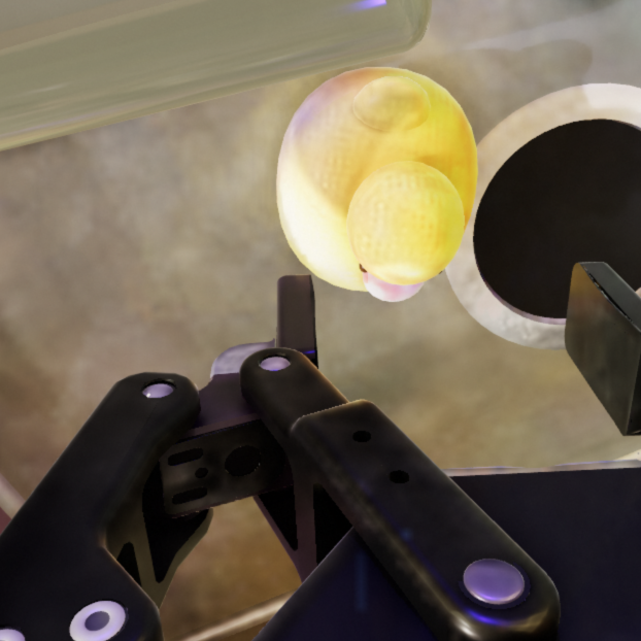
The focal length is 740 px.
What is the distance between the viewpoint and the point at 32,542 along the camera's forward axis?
8.5 centimetres

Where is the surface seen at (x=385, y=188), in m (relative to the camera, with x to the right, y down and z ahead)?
(0.018, -0.037, 0.208)

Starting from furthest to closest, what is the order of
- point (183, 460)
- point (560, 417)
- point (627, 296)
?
1. point (560, 417)
2. point (627, 296)
3. point (183, 460)

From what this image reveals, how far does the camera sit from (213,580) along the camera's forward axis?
13.75 inches

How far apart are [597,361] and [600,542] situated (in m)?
0.07

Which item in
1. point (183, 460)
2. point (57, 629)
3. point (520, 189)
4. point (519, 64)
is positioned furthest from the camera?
point (520, 189)

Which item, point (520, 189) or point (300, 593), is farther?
point (520, 189)

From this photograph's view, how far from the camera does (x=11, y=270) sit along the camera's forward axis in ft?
0.91

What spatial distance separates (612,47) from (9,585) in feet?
0.81

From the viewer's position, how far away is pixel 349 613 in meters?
0.08

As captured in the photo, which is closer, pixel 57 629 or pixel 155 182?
pixel 57 629

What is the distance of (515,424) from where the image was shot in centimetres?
31.6

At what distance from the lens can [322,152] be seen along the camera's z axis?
0.22m

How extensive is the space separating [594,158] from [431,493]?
0.24 m

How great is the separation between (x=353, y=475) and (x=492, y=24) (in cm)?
20.4

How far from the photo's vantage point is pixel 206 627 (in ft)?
1.19

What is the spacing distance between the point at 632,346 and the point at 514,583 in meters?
0.08

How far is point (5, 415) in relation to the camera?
0.30m

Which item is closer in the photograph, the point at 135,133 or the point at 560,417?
the point at 135,133

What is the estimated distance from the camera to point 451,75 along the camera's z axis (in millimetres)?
252

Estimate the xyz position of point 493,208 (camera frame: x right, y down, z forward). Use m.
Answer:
(0.068, -0.044, 0.290)

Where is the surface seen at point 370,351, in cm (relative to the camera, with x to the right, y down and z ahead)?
(2.0, 1.3, 29.9)

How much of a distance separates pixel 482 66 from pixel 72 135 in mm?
143
